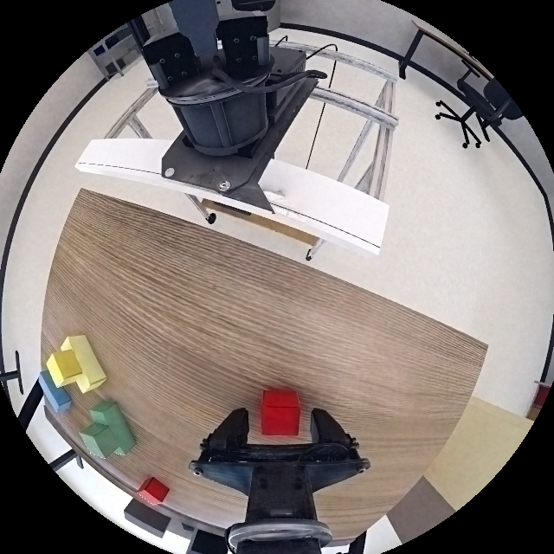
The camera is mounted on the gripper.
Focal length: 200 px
Input: Find the depth of the long green block at (113, 414).
Output: 13.7 cm
Input: Please report the distance between the lens and the red cube at (281, 404).
Output: 13.2 cm
Input: Give the depth of the yellow cube at (65, 364) relative to the camera.
Output: 10.9 cm
Input: Checking: how far is the long yellow block at (89, 363) from my camera right now?
Output: 14.2 cm
Input: Answer this for the image: the spot at pixel (312, 448) closer to the camera than the spot at pixel (380, 327)? Yes or no?
Output: Yes
Input: distance camera the spot at pixel (219, 398)
Output: 15.6 cm
Input: i need the depth for the spot at pixel (262, 139)
Output: 18.6 cm
Input: How far does the spot at pixel (150, 422) lie from the point of view of this shot?
Output: 15.1 cm
